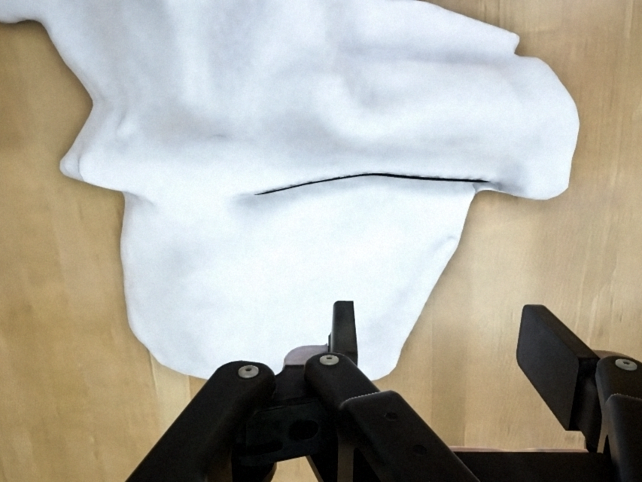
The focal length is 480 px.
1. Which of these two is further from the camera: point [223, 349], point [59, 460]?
point [59, 460]
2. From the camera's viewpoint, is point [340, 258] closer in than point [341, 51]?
nope
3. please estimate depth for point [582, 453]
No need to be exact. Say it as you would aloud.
nine centimetres
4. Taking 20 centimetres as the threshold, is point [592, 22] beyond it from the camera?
yep
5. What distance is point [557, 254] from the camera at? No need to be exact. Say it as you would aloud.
thirty-four centimetres
